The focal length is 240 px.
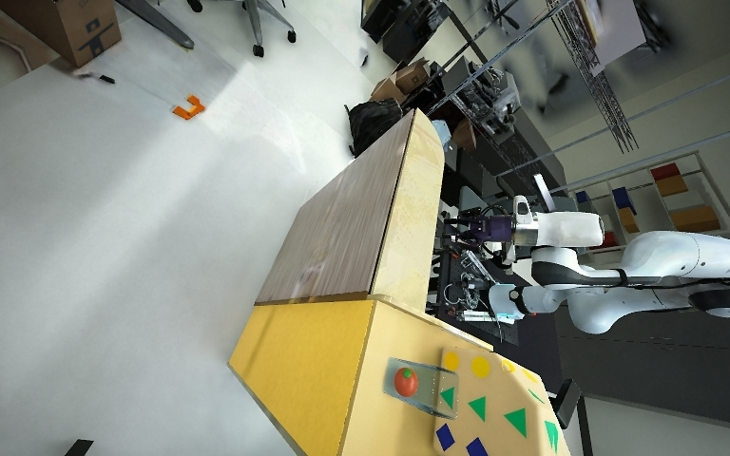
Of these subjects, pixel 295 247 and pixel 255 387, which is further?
pixel 295 247

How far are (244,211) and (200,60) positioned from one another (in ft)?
3.09

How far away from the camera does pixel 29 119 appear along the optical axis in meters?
0.93

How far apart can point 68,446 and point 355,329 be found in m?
1.15

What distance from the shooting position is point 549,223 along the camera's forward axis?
56.7 cm

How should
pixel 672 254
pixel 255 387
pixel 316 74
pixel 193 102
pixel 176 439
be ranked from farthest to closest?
pixel 316 74 → pixel 193 102 → pixel 176 439 → pixel 255 387 → pixel 672 254

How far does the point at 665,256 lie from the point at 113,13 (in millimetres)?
2159

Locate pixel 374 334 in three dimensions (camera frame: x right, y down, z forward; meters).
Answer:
(0.016, 0.190, 0.423)

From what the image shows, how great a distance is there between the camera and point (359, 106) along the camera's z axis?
1896 mm

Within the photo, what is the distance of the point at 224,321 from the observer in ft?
3.71

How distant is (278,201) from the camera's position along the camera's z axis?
1443 mm

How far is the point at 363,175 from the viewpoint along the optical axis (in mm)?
840

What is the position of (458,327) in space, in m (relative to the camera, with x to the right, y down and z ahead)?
(0.406, 0.431, 1.032)

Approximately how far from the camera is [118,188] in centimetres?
103.3

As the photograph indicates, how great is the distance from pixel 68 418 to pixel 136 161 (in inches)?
39.28

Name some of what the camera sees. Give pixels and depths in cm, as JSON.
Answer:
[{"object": "transparent container", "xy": [436, 381], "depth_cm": 39.1}, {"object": "orange bracket", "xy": [184, 113], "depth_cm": 125.8}, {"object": "desk chair", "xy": [252, 7], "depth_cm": 153.5}]

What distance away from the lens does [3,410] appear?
0.74 metres

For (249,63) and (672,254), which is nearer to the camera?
(672,254)
